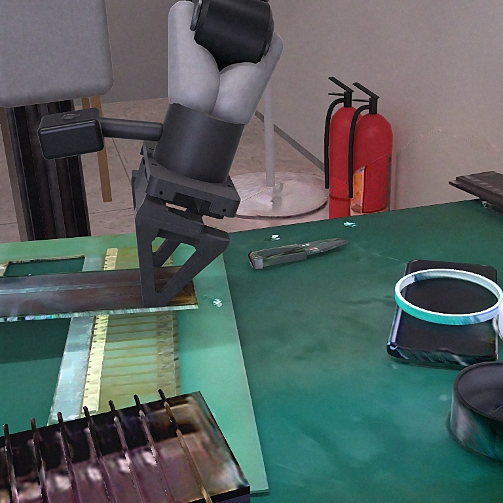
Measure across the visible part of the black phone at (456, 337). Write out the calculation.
Physical size ≈ 7.5 cm
Endpoints: (389, 330), (497, 342)
Size in the image = sqrt((497 - 389)^2 + (342 - 330)^2) = 109 px
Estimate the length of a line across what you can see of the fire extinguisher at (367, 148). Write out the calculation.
Physical size ≈ 14.5 cm
Endpoints: (348, 148), (392, 150)
Size in the image = sqrt((392 - 348)^2 + (150 - 148)^2) = 44 px
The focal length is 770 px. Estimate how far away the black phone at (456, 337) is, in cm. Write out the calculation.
Depth = focal length * physical size / size in the image = 770 * 7.5 / 109 = 53.0 cm
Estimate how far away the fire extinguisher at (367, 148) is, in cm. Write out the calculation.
Depth = focal length * physical size / size in the image = 770 * 14.5 / 44 = 253.8 cm
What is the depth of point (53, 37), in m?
1.003
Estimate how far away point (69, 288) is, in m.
0.589
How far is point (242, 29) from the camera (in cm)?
53.2
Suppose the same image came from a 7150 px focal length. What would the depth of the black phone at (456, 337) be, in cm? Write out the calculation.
Depth = focal length * physical size / size in the image = 7150 * 7.5 / 109 = 492.0 cm
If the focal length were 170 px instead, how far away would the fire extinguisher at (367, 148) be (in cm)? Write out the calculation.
Depth = focal length * physical size / size in the image = 170 * 14.5 / 44 = 56.0 cm
